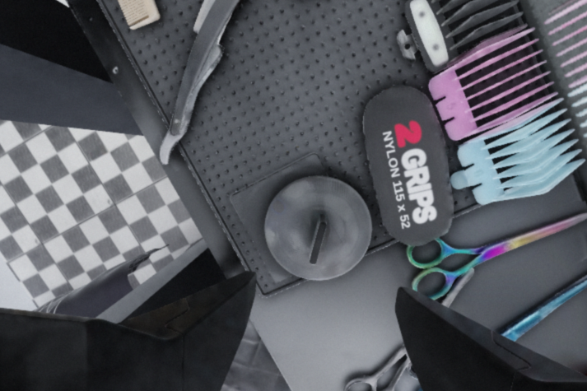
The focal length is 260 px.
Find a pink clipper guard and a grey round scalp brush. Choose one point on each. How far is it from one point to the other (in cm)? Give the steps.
Pink clipper guard: pixel (468, 126), depth ~ 17.9 cm
Grey round scalp brush: pixel (304, 239), depth ~ 18.3 cm
Gap in the image plane ~ 13.7 cm
Depth gap = 18.3 - 17.9 = 0.4 cm
Total distance = sqrt(gap in the image plane**2 + depth gap**2) = sqrt(13.7**2 + 0.4**2) = 13.7 cm
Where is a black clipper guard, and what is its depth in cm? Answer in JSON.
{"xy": [433, 24], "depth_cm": 17.0}
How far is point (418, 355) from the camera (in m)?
0.081
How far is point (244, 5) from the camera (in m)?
0.184
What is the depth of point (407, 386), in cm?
22.8
